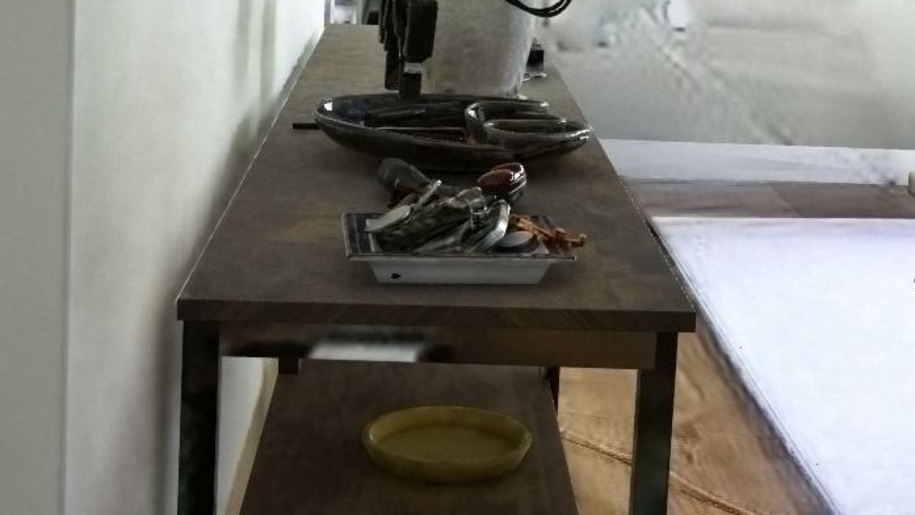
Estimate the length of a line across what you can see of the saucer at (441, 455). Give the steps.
Actual size ≈ 17.5 cm
Edges: (363, 444), (530, 444)
Size in pixels = 530 − 363 = 167 px
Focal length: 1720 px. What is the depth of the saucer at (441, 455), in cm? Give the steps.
Distance from the camera = focal length × actual size / size in pixels = 1720 × 17.5 / 167 = 180.2 cm
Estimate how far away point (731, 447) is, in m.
3.161
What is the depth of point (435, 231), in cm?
125.6
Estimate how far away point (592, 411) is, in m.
3.318
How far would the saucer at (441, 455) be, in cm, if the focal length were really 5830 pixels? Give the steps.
Distance from the camera = focal length × actual size / size in pixels = 5830 × 17.5 / 167 = 610.9 cm
